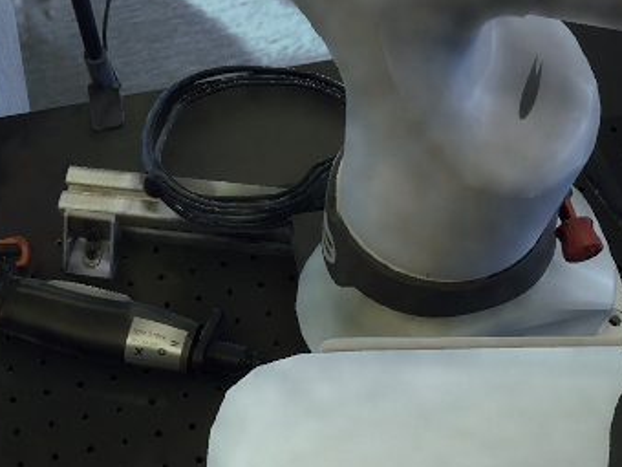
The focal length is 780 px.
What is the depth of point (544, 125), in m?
0.315
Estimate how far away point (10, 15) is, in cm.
172.4
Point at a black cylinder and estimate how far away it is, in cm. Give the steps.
Location: (59, 321)
Endpoints: (122, 364), (137, 302)
Size in pixels = sqrt((137 - 122)^2 + (364 - 302)^2) = 64 px
True size: about 4.7 cm
Distance from the camera = focal length * true size / size in pixels = 780 * 4.7 / 64 = 57.3 cm
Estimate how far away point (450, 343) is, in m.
0.202
